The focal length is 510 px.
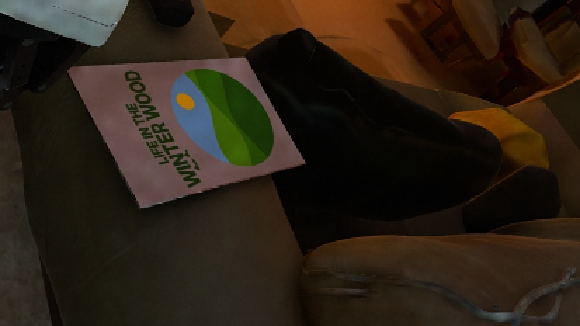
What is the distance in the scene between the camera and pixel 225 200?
0.500 meters

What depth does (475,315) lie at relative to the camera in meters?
0.371

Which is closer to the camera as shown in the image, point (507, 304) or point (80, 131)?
point (507, 304)

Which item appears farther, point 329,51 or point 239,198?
point 329,51

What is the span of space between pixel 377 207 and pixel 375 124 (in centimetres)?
19.7

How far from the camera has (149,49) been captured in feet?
1.826

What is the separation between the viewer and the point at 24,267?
49.0 cm

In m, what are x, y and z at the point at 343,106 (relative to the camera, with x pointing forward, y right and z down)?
(0.681, 0.070, -0.073)

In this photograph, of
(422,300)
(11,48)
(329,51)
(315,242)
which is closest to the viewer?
(11,48)

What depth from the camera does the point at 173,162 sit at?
47.6 centimetres

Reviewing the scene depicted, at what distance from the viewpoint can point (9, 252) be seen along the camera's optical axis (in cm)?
48.9

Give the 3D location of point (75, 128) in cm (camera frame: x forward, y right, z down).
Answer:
(49.5, -20.9, -3.3)

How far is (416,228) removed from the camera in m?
1.204

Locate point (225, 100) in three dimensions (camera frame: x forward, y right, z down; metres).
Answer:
(0.573, -0.072, -0.069)

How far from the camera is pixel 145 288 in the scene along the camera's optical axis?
16.84 inches

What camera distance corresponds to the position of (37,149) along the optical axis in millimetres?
505

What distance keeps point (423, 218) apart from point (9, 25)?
1148mm

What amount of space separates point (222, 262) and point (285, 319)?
0.081 m

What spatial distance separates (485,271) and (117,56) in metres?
0.411

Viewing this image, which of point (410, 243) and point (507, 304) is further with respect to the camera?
point (410, 243)

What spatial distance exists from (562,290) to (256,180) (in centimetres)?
32.5

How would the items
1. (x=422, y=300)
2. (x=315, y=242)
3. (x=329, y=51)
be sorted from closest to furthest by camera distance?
(x=422, y=300)
(x=329, y=51)
(x=315, y=242)

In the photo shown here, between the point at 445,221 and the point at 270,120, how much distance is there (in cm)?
82.2
